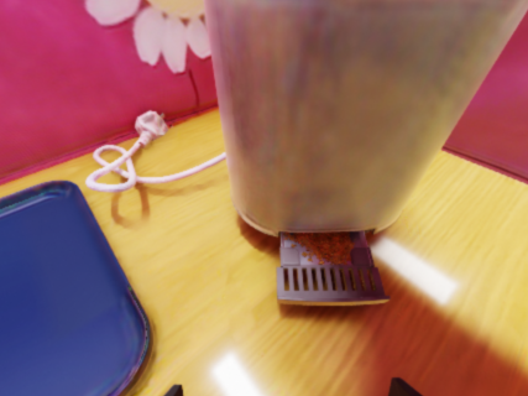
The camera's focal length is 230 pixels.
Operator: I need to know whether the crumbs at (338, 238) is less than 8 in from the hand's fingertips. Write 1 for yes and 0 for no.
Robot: 1
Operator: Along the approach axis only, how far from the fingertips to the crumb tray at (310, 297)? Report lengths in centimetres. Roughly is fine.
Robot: 5 cm along the approach axis.
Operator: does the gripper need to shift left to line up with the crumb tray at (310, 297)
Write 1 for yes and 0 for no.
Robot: 0
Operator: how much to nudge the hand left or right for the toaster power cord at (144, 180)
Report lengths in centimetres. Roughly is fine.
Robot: 13 cm left, more or less.
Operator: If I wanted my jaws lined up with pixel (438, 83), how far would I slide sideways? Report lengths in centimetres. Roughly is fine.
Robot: 6 cm right, approximately.
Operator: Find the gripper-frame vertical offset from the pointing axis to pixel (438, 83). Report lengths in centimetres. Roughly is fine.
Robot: Go 12 cm up.
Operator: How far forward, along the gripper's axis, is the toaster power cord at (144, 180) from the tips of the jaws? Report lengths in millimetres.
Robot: Something like 158 mm.
